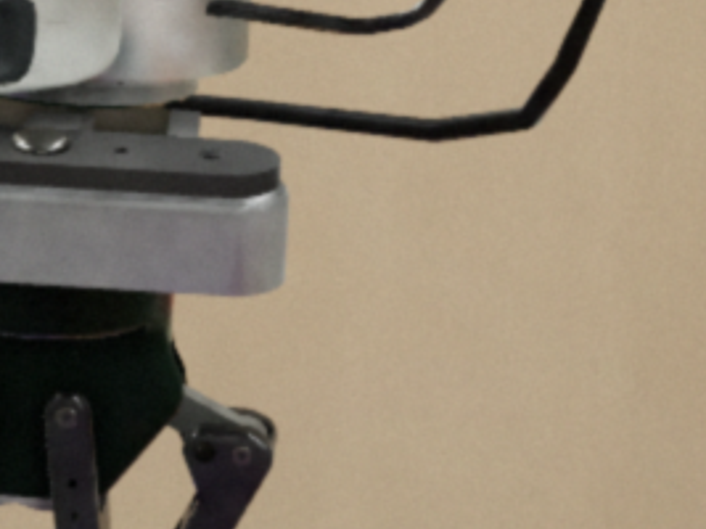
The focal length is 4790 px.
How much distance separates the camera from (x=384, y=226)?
116.05 inches

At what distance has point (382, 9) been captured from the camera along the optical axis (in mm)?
2914

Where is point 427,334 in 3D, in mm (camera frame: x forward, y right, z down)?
(2957, 46, 43)

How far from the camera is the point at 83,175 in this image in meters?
1.170

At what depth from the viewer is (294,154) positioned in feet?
9.567

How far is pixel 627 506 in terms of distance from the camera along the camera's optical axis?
2962 millimetres

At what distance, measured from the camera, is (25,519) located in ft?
9.472

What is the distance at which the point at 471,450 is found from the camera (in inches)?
116.68

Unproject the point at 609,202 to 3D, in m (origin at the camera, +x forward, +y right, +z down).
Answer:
(2.904, 0.155, -0.038)

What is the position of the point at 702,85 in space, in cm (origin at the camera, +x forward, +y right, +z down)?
(290.9, 21.2, -10.8)

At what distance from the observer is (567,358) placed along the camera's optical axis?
2.931 metres

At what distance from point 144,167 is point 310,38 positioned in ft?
5.691

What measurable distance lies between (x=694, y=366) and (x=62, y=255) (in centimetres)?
180.9

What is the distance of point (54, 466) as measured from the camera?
126.6cm
